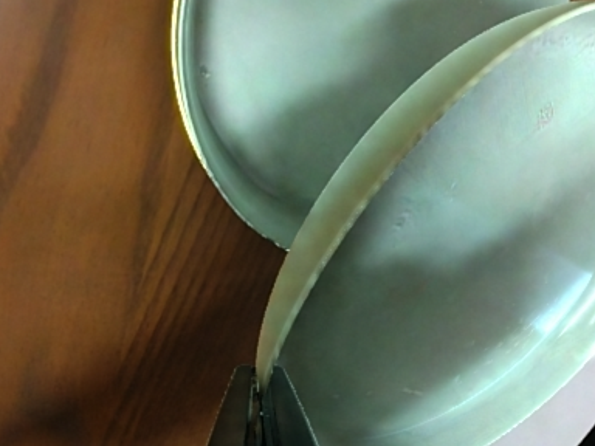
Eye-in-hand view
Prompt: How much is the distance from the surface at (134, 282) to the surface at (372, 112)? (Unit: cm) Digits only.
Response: 12.0

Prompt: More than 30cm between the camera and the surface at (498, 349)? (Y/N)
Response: N.

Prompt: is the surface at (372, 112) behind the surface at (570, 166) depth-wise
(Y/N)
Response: Y.

